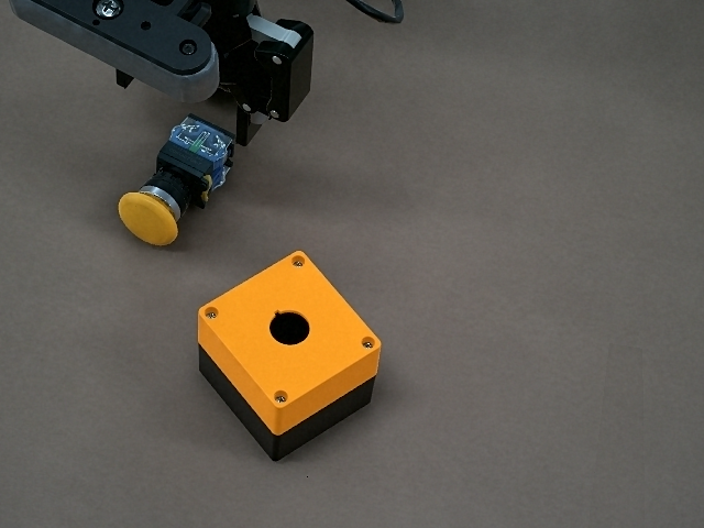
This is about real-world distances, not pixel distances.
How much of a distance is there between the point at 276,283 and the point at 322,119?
0.592 ft

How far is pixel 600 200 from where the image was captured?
1.385 meters

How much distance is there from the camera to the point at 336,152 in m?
1.392

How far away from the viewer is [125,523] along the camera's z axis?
124.3 centimetres

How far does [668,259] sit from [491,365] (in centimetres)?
13.7

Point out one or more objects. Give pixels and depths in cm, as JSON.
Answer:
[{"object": "yellow push button", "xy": [167, 200], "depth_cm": 132.4}, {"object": "orange box", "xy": [296, 329], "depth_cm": 131.5}]

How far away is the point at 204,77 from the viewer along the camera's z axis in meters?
1.120

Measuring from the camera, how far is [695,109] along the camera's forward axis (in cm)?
142.9

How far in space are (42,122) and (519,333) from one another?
325 millimetres

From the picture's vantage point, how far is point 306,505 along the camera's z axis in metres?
1.256

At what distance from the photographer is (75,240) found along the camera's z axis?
4.406 feet

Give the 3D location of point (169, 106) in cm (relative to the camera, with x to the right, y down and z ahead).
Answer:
(-11.4, -9.9, 140.3)

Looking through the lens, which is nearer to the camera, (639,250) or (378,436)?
(378,436)

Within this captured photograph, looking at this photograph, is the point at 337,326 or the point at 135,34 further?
the point at 337,326

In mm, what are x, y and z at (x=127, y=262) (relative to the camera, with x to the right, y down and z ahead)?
(-135, -1, 1337)

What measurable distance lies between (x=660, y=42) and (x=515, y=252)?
0.198 metres

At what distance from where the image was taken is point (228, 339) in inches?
48.65

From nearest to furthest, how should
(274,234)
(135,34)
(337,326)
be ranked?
(135,34), (337,326), (274,234)
